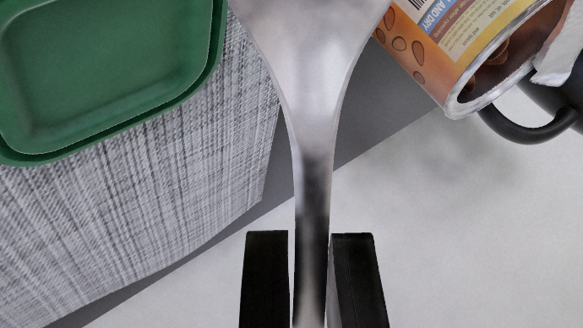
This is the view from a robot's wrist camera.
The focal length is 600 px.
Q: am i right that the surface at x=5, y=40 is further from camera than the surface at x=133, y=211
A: No.
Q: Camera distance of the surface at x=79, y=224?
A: 281 mm.
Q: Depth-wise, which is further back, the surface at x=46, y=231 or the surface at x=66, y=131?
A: The surface at x=46, y=231.
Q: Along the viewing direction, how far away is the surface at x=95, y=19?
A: 177 mm.
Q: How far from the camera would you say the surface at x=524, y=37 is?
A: 315 mm.
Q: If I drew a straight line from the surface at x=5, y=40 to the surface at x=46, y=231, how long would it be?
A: 127 mm.
